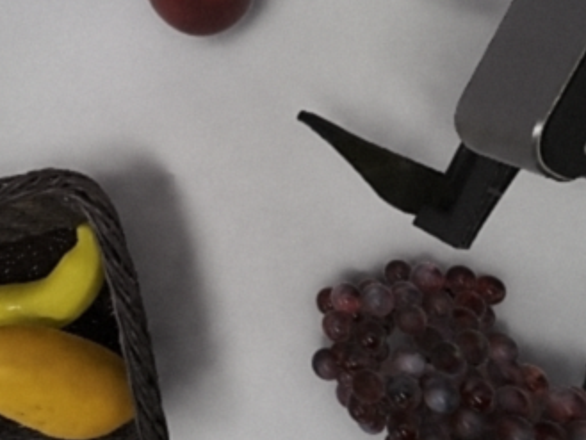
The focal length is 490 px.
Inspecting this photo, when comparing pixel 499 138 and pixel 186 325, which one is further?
pixel 186 325

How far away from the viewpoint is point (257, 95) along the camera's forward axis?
0.338 m

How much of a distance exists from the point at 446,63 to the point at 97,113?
24.6 cm

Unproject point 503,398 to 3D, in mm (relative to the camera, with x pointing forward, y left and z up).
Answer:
(316, -111, -94)

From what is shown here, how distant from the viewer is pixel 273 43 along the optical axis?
1.098 ft

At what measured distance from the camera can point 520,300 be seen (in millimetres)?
369

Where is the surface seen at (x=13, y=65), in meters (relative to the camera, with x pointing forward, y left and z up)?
(0.322, 0.206, 0.114)

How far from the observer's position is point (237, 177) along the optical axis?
0.345 meters

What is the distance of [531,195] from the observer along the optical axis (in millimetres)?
361

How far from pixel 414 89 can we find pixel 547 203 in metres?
0.113

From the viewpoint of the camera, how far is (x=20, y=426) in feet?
1.147

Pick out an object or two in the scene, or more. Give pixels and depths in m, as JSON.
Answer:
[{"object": "yellow orange mango", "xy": [40, 383], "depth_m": 0.278}]

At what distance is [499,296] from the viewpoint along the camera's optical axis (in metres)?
0.348

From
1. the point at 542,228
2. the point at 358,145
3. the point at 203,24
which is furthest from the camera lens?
the point at 542,228

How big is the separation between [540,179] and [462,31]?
0.111 meters

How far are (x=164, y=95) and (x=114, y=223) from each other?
0.388ft

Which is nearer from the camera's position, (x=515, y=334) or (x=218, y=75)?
(x=218, y=75)

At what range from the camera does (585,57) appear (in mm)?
115
